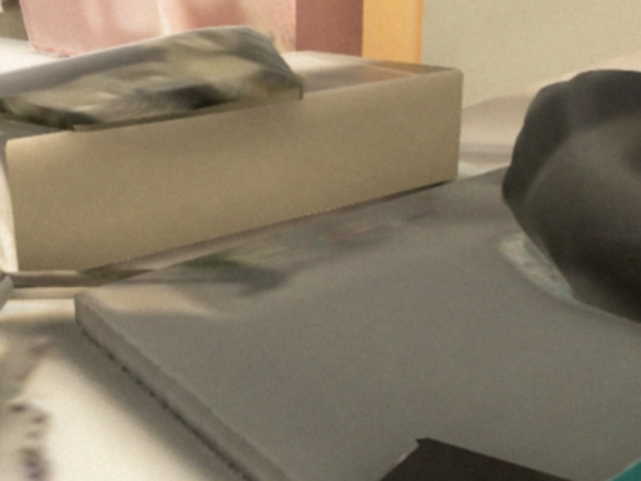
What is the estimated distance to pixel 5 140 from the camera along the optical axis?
5.22 inches

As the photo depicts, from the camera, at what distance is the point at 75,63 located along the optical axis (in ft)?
0.525

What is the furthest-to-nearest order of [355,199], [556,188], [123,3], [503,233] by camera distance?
[123,3]
[355,199]
[503,233]
[556,188]

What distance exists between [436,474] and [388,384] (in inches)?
1.65

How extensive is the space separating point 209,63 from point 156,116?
21 mm

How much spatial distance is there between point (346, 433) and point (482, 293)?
0.040 meters

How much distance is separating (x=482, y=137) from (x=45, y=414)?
0.143 meters

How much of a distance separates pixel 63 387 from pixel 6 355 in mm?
12

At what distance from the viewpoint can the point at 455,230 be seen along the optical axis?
150 millimetres

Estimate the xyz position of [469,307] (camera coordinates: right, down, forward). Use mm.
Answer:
(19, 8, 123)

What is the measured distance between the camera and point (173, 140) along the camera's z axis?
0.486ft

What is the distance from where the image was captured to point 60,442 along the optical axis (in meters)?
0.101

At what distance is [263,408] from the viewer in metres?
0.099

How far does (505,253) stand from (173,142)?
5.3cm

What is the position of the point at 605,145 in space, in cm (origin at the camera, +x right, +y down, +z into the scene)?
(3.7, -1.2, 12.6)

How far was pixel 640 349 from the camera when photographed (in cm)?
11.2

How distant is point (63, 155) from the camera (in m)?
0.137

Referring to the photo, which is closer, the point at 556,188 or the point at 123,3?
the point at 556,188

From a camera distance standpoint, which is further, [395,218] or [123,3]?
[123,3]

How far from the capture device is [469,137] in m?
0.225

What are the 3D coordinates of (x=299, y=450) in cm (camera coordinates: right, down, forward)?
(-0.2, 2.0, 9.1)

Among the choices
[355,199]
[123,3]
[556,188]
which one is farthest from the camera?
[123,3]

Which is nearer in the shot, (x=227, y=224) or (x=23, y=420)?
(x=23, y=420)
